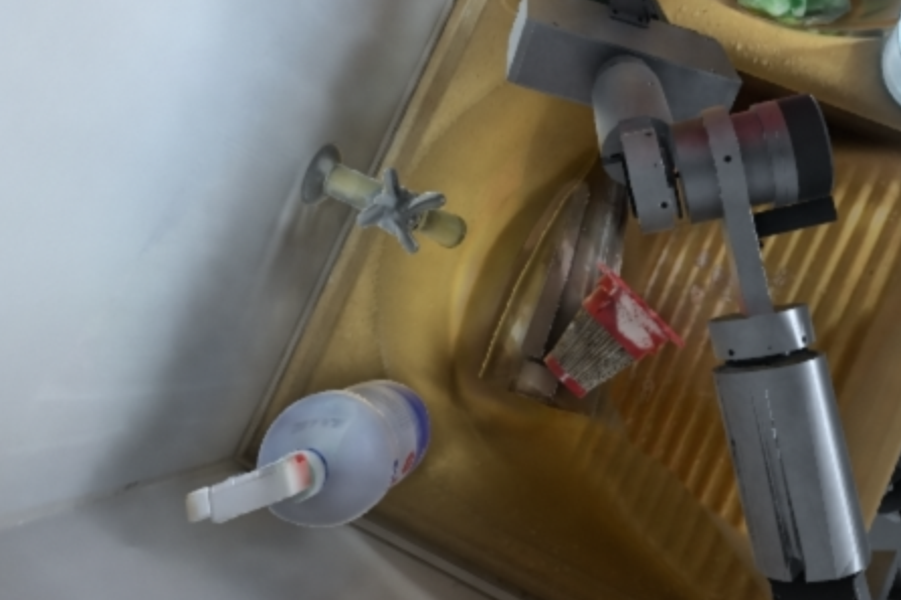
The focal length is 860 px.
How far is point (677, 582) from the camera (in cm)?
72.1
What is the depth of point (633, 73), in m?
0.50
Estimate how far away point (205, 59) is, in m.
0.43
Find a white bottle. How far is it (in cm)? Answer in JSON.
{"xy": [362, 419], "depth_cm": 54.8}
